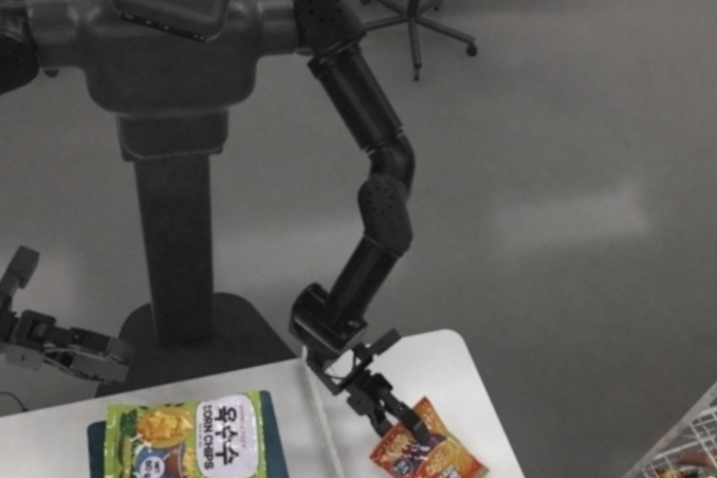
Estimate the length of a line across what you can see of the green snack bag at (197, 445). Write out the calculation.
Actual size ≈ 24.2 cm
Edge pixels: (104, 455), (263, 439)
Size in the image = √((263 − 104)² + (455 − 439)²) = 160 px
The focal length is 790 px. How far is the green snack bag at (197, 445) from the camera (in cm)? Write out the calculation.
Distance = focal length × actual size ÷ size in the image = 790 × 24.2 ÷ 160 = 119.5 cm
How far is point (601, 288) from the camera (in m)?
2.948
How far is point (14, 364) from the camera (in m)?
1.113
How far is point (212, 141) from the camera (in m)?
1.372
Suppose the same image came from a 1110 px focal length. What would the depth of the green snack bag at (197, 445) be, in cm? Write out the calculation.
Distance = focal length × actual size ÷ size in the image = 1110 × 24.2 ÷ 160 = 167.9 cm
